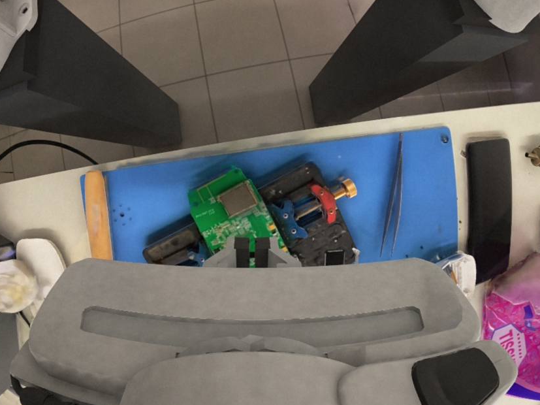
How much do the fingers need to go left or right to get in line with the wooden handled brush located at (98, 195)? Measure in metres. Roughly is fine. left by 0.13 m
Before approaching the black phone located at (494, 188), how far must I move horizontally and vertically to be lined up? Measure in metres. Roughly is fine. right by 0.26 m and up by 0.01 m
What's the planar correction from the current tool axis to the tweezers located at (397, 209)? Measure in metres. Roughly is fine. right by 0.13 m and up by 0.00 m
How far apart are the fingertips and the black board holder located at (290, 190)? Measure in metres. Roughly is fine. ~0.06 m
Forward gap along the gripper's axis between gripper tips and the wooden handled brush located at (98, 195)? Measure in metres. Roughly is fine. ~0.04 m
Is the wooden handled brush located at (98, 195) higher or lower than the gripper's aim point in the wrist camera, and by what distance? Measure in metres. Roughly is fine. up by 0.02 m
